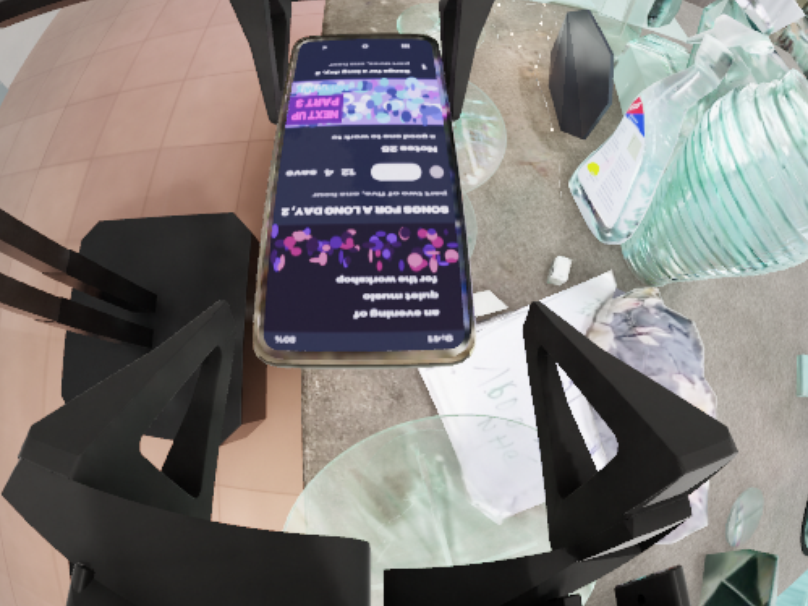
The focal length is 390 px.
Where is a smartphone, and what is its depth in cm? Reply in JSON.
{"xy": [368, 193], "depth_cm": 13.7}
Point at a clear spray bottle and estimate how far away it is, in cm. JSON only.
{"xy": [620, 200], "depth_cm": 32.1}
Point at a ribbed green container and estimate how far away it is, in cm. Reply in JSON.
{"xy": [769, 154], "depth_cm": 16.1}
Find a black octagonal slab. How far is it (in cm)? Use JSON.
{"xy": [586, 91], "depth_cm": 36.0}
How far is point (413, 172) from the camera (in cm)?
14.1
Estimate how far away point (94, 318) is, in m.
0.641
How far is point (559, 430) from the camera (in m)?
0.099
